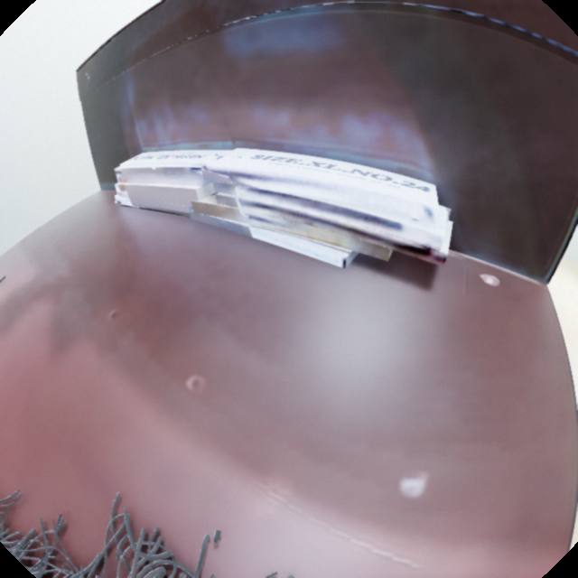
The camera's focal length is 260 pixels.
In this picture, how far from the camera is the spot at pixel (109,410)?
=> 0.063 metres.
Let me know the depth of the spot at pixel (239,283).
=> 0.106 metres.
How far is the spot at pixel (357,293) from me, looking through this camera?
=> 0.098 metres.
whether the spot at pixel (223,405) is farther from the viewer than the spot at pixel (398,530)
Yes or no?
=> Yes.
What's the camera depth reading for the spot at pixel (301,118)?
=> 0.117 metres.
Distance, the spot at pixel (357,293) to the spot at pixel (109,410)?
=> 0.096 metres.
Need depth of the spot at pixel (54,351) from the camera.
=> 0.078 metres.
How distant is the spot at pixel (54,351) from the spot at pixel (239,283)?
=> 0.088 metres.
